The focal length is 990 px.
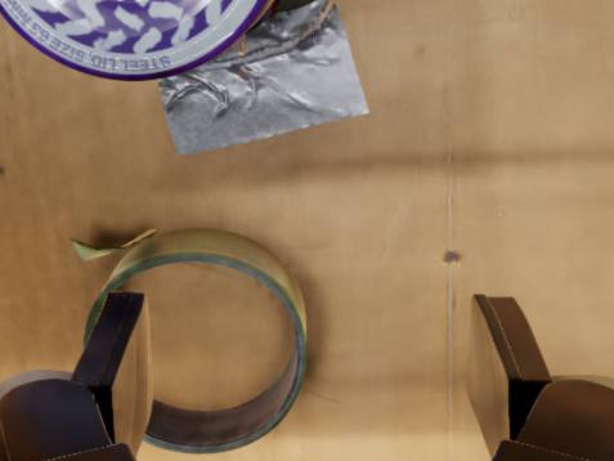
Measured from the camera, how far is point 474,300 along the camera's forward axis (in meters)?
0.174

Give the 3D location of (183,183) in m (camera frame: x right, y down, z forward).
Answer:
(-0.045, -0.017, 0.361)

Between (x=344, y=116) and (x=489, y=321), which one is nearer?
(x=489, y=321)

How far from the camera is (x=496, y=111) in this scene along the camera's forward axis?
1.158 feet

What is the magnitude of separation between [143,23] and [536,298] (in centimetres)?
21.9

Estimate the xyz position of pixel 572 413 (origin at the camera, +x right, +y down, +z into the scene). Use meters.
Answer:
(0.035, 0.024, 0.132)

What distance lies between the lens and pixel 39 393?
0.449 feet

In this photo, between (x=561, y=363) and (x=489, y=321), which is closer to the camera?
(x=489, y=321)

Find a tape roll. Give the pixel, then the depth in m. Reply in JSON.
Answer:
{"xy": [232, 249], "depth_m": 0.352}

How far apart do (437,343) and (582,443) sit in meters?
0.259

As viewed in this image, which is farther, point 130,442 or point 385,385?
point 385,385

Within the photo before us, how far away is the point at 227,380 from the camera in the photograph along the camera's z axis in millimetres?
388

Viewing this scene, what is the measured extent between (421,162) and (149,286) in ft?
0.367

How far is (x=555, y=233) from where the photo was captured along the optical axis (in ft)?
1.210

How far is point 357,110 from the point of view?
1.155 feet

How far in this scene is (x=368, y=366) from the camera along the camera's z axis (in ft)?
1.268

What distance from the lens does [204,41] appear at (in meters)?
0.209

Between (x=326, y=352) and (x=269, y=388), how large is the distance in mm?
27
